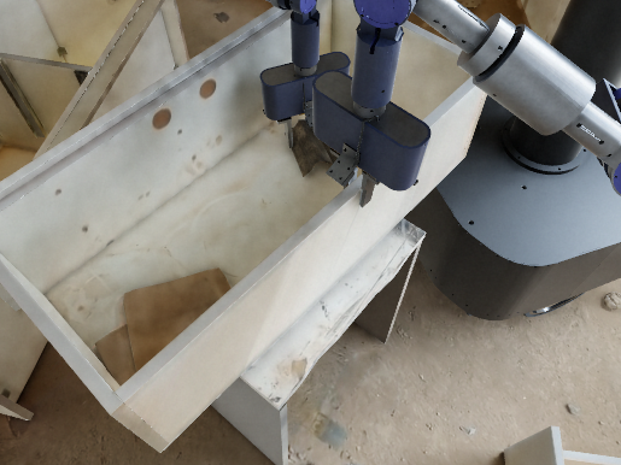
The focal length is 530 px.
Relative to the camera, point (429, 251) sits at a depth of 134 cm.
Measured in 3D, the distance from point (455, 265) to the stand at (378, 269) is 39 cm.
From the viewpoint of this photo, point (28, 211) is 76 cm away.
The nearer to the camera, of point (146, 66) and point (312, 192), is point (312, 192).
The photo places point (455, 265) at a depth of 125 cm.
